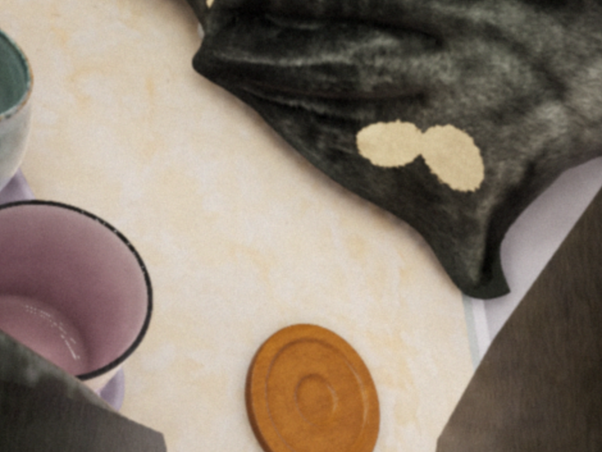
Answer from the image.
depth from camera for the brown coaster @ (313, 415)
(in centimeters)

53.7 centimetres from the camera.

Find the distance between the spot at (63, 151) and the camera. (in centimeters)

Close to 52.1 centimetres.

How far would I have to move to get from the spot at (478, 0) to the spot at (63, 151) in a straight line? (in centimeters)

The distance is about 29.0 centimetres.

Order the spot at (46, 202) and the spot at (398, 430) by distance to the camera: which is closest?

The spot at (46, 202) is closer to the camera.

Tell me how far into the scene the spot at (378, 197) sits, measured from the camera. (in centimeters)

About 63.0 centimetres from the camera.

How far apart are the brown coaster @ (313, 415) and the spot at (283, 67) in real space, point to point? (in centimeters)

24.9 centimetres

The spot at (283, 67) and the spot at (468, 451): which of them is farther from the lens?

The spot at (283, 67) is more distant.

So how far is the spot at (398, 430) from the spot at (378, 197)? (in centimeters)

~18.4 centimetres

